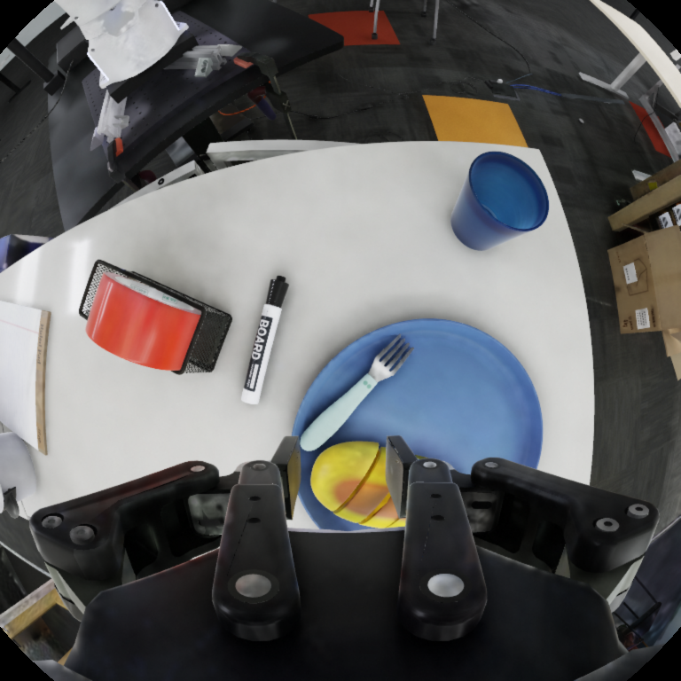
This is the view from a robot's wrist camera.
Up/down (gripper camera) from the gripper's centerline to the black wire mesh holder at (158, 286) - up
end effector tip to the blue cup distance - 28 cm
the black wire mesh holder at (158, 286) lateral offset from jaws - left by 16 cm
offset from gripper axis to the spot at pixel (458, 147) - right by 13 cm / up by 28 cm
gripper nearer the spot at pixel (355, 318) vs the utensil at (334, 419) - the utensil
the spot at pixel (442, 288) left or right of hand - right
